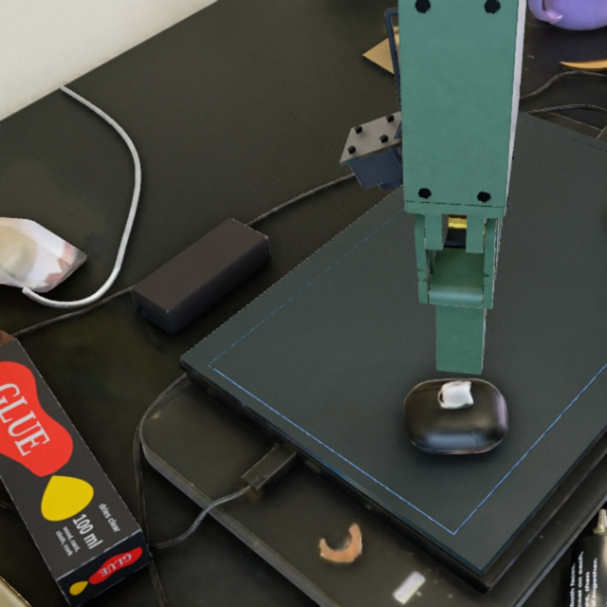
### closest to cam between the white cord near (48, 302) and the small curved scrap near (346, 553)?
the small curved scrap

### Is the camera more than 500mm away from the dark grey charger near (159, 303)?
yes

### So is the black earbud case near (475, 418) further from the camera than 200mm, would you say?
yes

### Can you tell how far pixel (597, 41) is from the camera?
roughly 921mm

